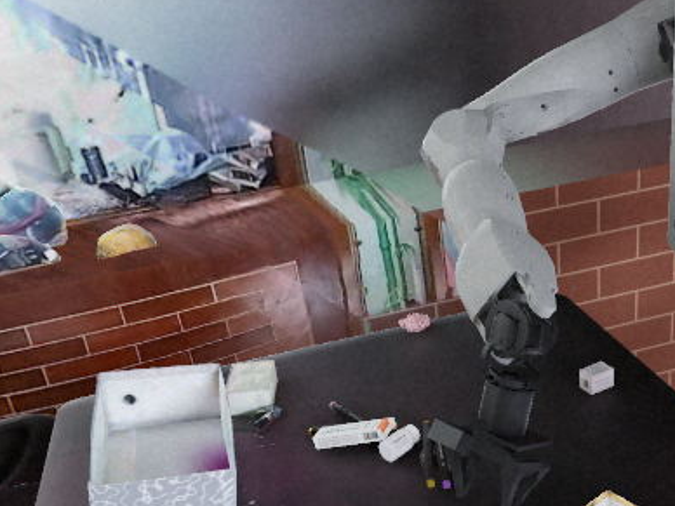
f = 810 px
From the cream carton at (253, 390), how far is the grey shoe box at (187, 472) in m? Digits only. 0.19
What's the camera depth reading for the spot at (613, 68) in m? Digits only. 1.19
Let me know whether the grey shoe box at (187, 472) is farther from the camera than 0.9 m. yes
Compute the depth of the cream carton at (253, 390) in camera coordinates. Give it in m. Digits only. 1.38
